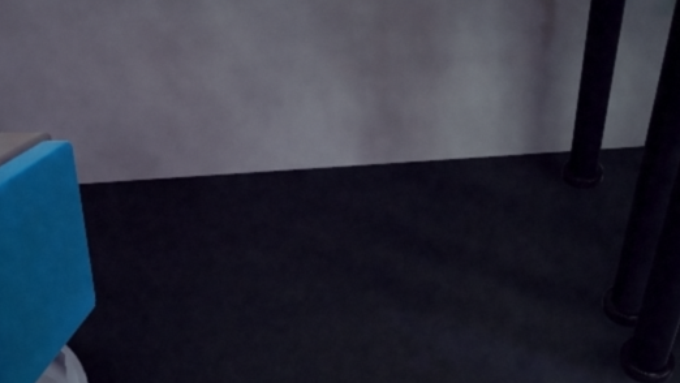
- Give the depth of the point at (481, 22) relative to the camera. (in cm) A rough figure will do. Number only.
= 115
- What's the camera depth reading for the point at (459, 296)? (in cm) A rough figure will do. Number only.
= 108
- What's the length of the vector from the point at (486, 136) to the point at (481, 22)? (in cm) A rough figure will do. Number only.
= 23
